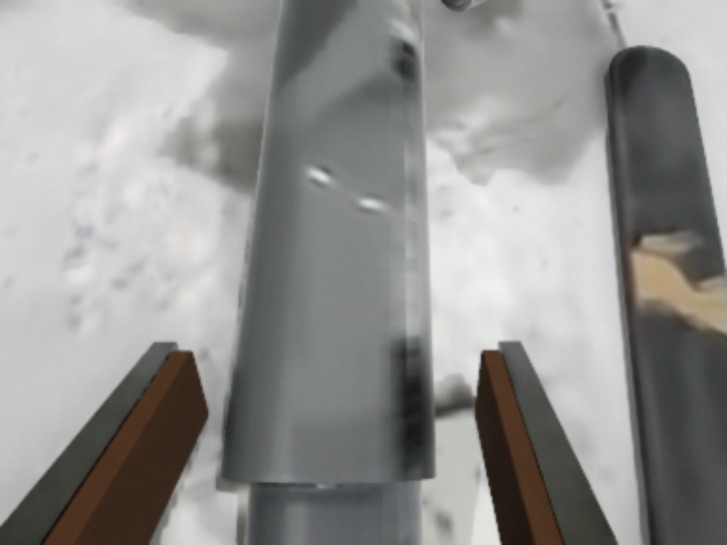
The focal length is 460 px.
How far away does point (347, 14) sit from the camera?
87 mm

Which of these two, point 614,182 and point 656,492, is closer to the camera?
point 656,492

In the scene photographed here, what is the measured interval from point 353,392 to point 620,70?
4.34 inches

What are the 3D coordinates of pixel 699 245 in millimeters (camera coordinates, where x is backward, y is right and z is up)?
(-97, 74, 6)

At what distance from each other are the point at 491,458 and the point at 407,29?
81 millimetres

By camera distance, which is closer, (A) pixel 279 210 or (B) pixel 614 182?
(A) pixel 279 210

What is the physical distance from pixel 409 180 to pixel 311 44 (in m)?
0.03

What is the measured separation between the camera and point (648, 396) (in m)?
0.09

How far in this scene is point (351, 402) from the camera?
6.1 cm

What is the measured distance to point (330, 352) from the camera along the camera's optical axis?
63 millimetres

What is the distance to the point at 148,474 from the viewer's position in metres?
0.07

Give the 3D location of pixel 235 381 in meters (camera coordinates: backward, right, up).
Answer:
(-0.070, -0.019, -0.016)

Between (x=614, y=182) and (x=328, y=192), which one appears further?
(x=614, y=182)

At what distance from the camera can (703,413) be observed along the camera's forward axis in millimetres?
84

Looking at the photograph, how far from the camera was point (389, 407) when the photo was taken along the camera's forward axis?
0.205 feet

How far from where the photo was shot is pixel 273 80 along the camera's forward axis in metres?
0.09

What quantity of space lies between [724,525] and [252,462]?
0.08 meters
